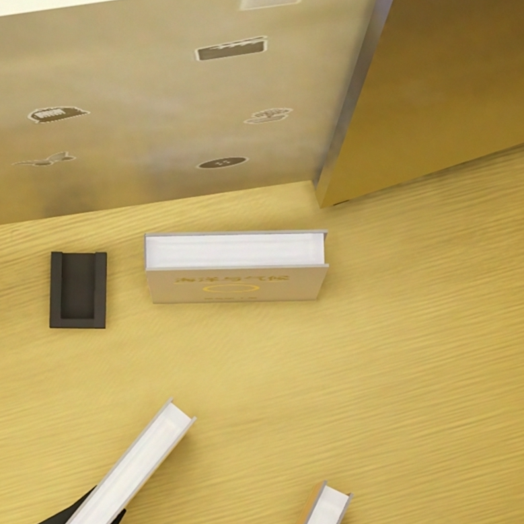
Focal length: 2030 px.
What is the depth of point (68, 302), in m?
2.085
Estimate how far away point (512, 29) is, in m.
1.407
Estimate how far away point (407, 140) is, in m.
1.740
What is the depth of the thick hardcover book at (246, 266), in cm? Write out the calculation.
Physical size ≈ 16.7 cm
Endpoints: (144, 268), (328, 265)
Size in pixels = √((328 - 144)² + (268 - 265)²) = 184 px
Distance = focal length × physical size / size in pixels = 2030 × 16.7 / 184 = 184.2 cm
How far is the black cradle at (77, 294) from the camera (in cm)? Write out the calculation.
Physical size ≈ 8.0 cm
Endpoints: (77, 328), (78, 253)
Size in pixels = √((78 - 77)² + (328 - 253)²) = 75 px
Distance = focal length × physical size / size in pixels = 2030 × 8.0 / 75 = 216.5 cm
